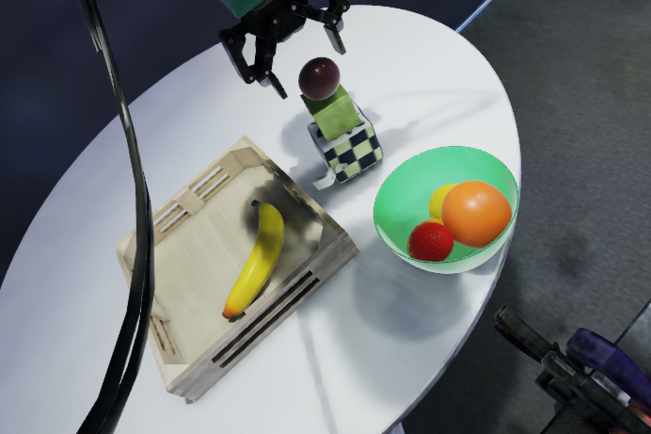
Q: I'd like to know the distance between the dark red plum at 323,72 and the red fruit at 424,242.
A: 24.3 centimetres
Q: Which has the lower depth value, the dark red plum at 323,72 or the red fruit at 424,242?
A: The red fruit
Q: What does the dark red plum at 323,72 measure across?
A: 5.3 centimetres
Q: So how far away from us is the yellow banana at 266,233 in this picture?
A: 58.1 centimetres
